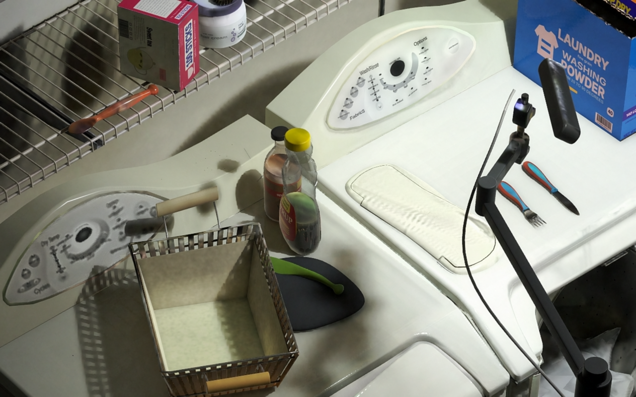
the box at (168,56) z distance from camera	4.16 metres
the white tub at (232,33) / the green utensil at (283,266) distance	0.41 metres
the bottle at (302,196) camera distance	4.28 metres
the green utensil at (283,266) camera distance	4.31 metres
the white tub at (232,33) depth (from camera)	4.27 metres
